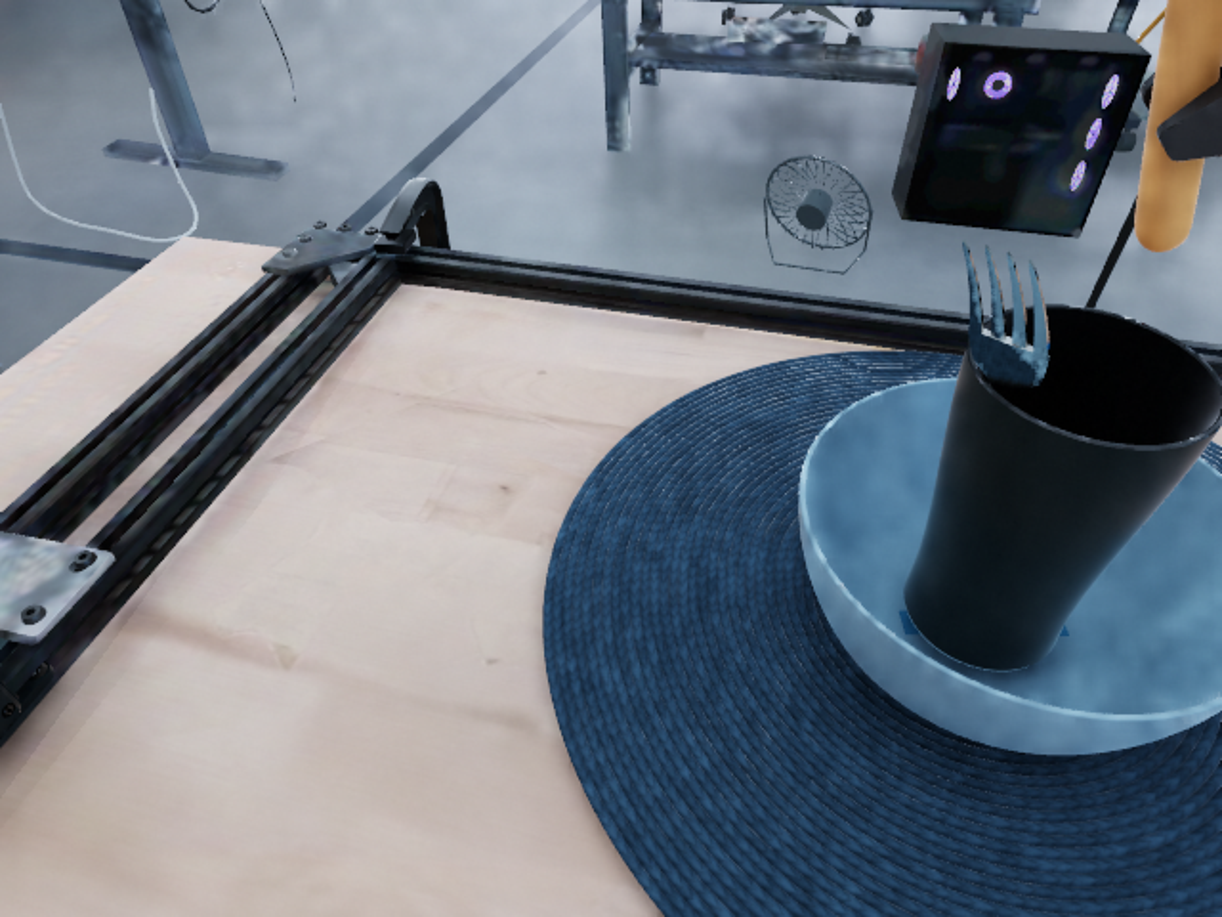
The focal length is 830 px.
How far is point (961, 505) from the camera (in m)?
0.29
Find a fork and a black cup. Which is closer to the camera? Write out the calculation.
Fork: pixel (1022, 362), depth ≈ 24.7 cm
Black cup: pixel (1146, 421), depth ≈ 29.2 cm
Compare the depths: 24.7 < 29.2
Closer: fork
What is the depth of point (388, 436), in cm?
45.9
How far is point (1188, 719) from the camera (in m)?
0.25
